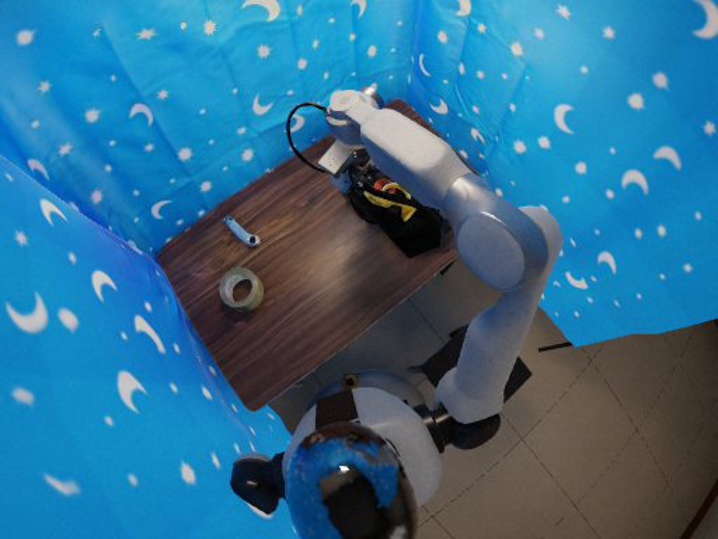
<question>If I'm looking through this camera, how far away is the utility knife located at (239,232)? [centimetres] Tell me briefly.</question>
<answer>Depth: 102.4 cm.</answer>
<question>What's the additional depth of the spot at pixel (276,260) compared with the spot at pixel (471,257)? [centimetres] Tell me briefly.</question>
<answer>By about 61.5 cm.</answer>
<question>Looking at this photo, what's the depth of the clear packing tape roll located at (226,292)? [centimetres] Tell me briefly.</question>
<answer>Looks like 93.1 cm.</answer>
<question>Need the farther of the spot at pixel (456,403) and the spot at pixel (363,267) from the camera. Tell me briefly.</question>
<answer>That would be the spot at pixel (363,267).</answer>
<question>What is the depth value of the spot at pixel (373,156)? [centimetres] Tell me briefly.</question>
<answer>51.7 cm or so.</answer>
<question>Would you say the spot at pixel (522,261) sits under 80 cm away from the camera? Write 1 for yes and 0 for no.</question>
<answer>1</answer>
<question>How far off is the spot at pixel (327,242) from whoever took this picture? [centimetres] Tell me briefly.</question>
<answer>It's about 103.0 cm away.</answer>
